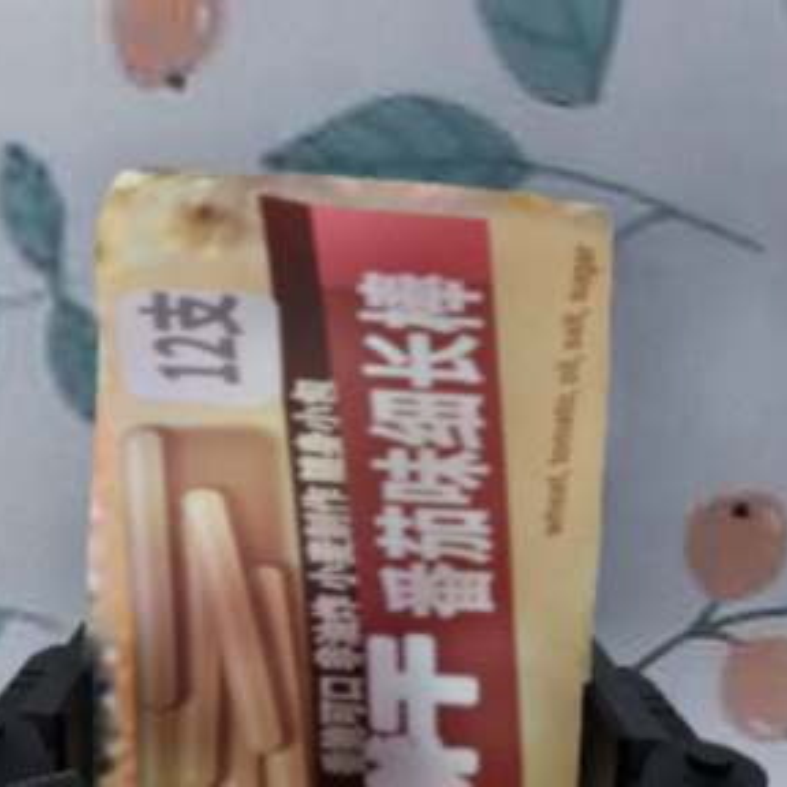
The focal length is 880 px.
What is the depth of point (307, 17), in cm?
16.9
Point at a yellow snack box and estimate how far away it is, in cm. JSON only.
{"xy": [444, 520], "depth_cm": 12.0}
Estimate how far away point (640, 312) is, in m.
0.172
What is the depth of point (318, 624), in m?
0.122
